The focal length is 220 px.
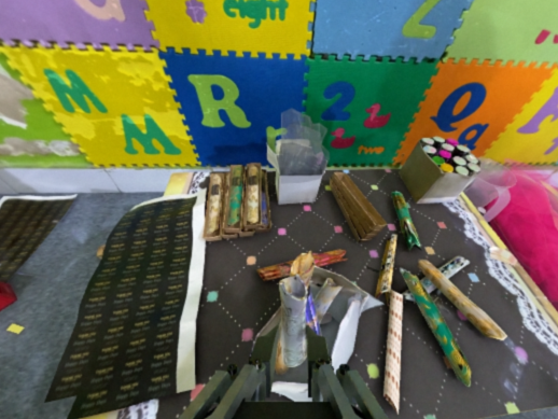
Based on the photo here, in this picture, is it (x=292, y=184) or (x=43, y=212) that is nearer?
(x=292, y=184)

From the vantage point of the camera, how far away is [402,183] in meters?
0.446

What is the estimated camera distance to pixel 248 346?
279mm

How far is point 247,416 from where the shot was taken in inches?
3.85

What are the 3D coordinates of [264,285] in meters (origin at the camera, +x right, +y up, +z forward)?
(-0.015, -0.106, 0.322)

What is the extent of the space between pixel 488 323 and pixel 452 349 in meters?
0.065

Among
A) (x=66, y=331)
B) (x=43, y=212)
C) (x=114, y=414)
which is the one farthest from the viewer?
(x=43, y=212)

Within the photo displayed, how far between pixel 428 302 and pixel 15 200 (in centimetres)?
107.5

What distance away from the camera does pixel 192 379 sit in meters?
0.257

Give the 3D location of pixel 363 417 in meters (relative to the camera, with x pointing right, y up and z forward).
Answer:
(0.036, -0.084, 0.092)

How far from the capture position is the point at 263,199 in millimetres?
397

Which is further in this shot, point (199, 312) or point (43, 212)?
point (43, 212)

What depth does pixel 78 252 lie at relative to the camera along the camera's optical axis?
0.651 metres

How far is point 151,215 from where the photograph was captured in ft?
1.276

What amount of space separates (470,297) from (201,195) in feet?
1.469

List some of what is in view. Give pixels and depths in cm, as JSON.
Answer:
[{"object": "sticker sheet", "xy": [10, 238], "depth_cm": 68.0}, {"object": "curved silvery-white sheet", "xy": [287, 288], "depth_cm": 17.5}, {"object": "large black sticker sheets", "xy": [148, 281], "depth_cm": 32.5}, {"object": "narrow box", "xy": [205, 237], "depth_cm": 35.3}]

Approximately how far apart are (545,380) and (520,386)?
3.5 cm

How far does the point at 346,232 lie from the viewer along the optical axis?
0.374 m
